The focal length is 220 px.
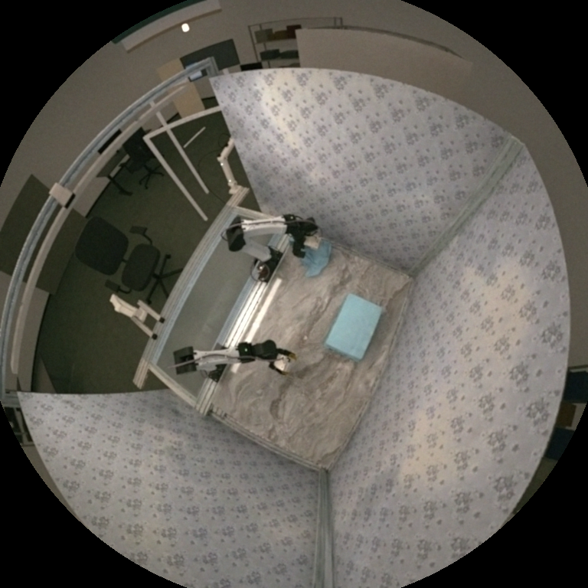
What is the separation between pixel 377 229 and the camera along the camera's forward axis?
0.955m

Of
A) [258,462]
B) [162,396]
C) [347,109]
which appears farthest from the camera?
[162,396]

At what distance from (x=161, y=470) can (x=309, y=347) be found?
85.1 centimetres

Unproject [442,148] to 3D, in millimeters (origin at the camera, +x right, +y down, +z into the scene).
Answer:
(441, -429, 427)

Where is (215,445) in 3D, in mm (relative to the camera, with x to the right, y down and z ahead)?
(-356, 690, 764)

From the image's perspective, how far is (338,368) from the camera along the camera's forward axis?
1001mm

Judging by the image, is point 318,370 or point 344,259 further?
point 344,259

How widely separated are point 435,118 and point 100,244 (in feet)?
8.046

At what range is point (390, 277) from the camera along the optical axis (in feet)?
3.618

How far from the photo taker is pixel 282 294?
114.9cm

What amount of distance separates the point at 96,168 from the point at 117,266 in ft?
6.005

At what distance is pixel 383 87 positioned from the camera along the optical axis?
347 mm

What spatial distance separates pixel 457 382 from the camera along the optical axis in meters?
0.376

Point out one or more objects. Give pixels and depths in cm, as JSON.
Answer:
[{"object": "light blue plastic basket", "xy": [347, 331], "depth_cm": 96.2}]

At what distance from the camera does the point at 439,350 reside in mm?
533

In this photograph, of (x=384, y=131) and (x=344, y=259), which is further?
(x=344, y=259)

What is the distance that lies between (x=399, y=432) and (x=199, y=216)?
280.8 cm

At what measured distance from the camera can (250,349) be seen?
2.808 feet
